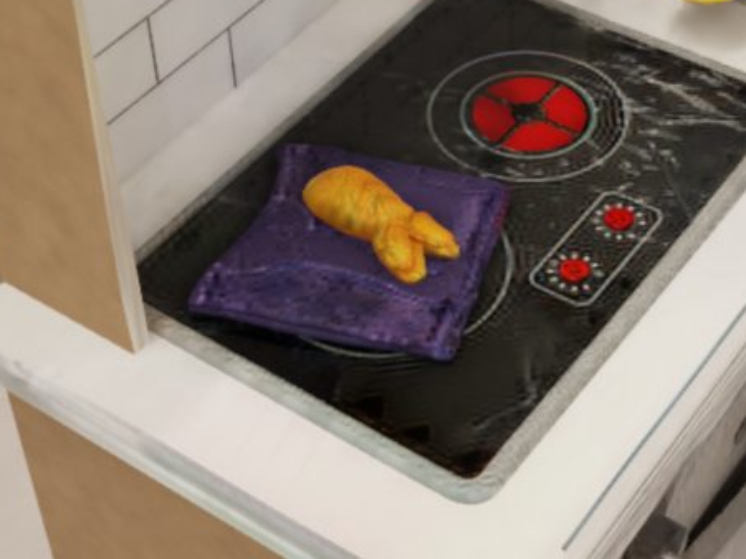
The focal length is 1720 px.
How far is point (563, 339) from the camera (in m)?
0.68
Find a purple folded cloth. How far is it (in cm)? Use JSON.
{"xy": [306, 298], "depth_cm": 69.0}
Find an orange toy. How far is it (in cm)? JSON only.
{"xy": [349, 209], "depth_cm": 71.1}
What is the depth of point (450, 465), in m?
0.64
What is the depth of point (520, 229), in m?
0.73
